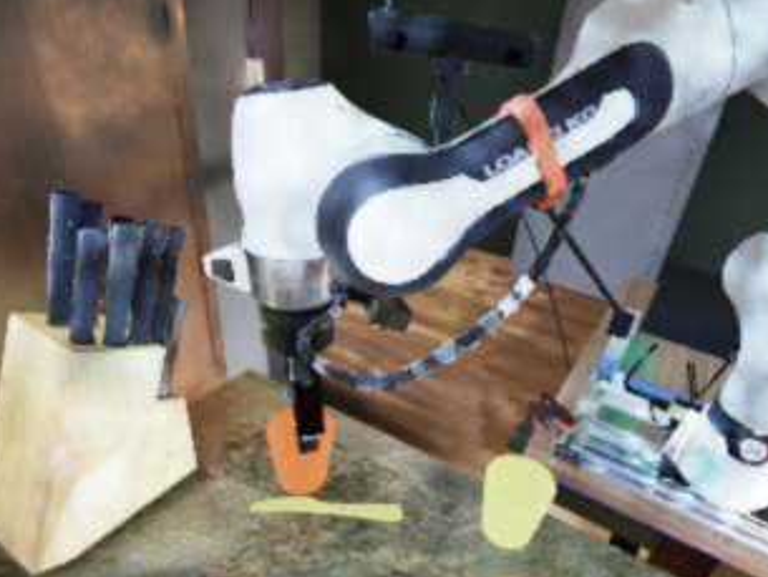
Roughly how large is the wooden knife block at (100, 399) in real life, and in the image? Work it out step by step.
Real span ≈ 33.7 cm
Opposite edges: (76, 556), (130, 217)
Span in pixels = sqrt((130 - 76)^2 + (556 - 217)^2) = 343 px
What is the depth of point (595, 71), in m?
0.30
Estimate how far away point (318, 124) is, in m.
0.37
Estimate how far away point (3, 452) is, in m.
0.46
